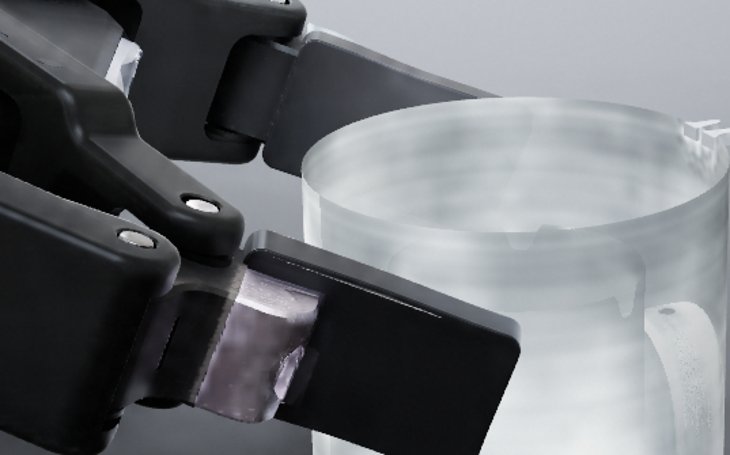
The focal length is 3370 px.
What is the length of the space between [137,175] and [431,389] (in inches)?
1.81

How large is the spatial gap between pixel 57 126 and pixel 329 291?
0.04 m

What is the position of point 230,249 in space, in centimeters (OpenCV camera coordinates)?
(-1.7, 0.3, 41.8)

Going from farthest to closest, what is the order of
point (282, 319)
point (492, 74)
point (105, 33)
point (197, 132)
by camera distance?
point (492, 74)
point (197, 132)
point (105, 33)
point (282, 319)

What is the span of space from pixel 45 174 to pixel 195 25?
0.07 meters

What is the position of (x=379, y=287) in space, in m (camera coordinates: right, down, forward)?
(0.002, 0.008, 0.423)

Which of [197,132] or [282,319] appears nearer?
[282,319]

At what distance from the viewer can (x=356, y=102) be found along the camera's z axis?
512 mm

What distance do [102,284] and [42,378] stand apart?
14mm

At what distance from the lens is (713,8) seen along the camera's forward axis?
722 millimetres

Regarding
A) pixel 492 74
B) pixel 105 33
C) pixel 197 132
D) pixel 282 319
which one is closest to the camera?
pixel 282 319

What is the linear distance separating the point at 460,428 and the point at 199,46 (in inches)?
3.86

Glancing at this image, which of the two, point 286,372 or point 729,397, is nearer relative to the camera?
point 286,372

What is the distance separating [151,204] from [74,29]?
0.06 meters

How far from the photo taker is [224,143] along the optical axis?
1.690ft

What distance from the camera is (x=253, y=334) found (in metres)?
0.41

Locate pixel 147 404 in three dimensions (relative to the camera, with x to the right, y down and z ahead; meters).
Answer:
(-0.027, 0.022, 0.423)

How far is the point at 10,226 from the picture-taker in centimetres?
39.6

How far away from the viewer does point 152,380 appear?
413mm

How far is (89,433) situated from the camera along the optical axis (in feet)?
1.32

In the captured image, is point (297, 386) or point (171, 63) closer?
point (297, 386)

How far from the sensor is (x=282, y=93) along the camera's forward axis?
1.686 ft

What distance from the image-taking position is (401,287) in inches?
16.77
